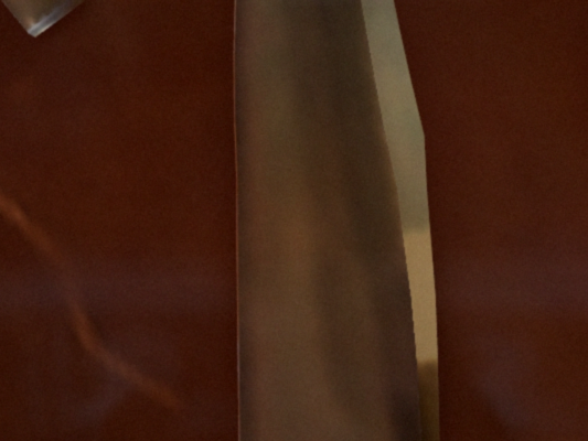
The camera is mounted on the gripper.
distance from camera to pixel (269, 128) (cm) = 7.3
lens-to-pixel (338, 406) distance (cm) = 7.4
estimated depth of pixel (387, 210) (cm) = 7.7
